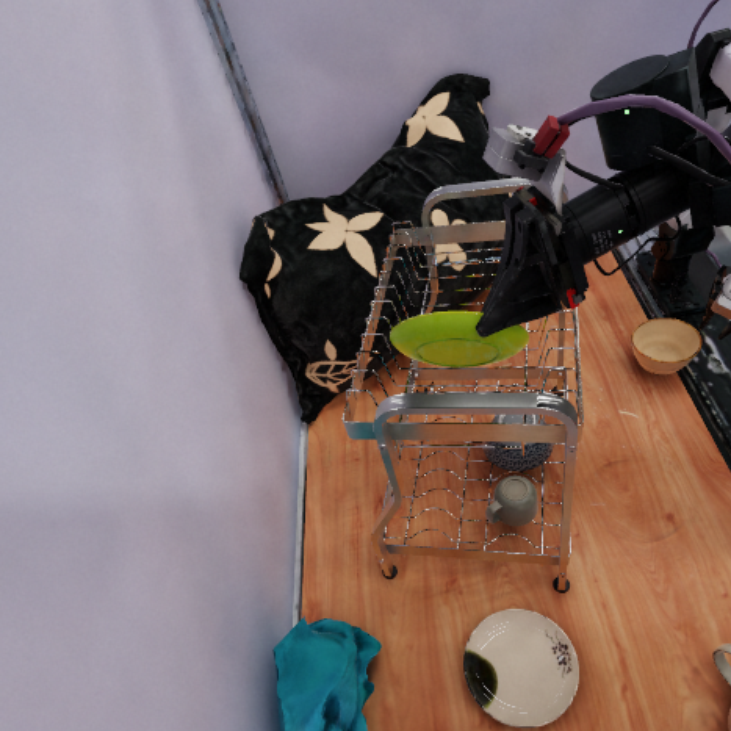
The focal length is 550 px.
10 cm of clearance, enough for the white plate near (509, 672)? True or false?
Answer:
false
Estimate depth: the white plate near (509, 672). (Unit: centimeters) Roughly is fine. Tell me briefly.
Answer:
75 cm.
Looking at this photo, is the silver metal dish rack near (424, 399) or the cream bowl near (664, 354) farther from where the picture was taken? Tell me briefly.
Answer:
Farther: the cream bowl
